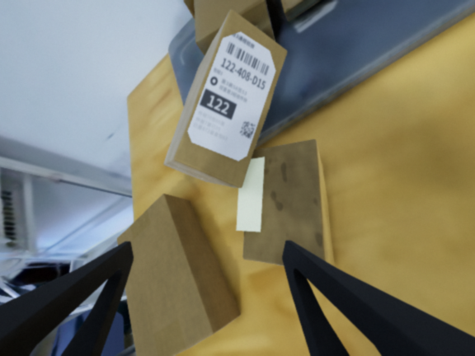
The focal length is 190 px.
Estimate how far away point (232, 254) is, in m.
0.270
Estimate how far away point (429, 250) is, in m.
0.166
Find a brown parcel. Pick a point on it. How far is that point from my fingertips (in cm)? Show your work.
Where the fingertips would meet: at (207, 250), depth ≈ 11.0 cm
Brown parcel: at (241, 68), depth ≈ 19.2 cm
Ahead = object depth − fingertip depth = 19.2 − 11.0 = 8.2 cm
Right of the fingertips ≈ 3.3 cm
Down from the fingertips ≈ -15.4 cm
Total distance = √(ahead² + right² + down²) = √(8.2² + 3.3² + (-15.4)²) = 17.8 cm
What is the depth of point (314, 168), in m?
0.170
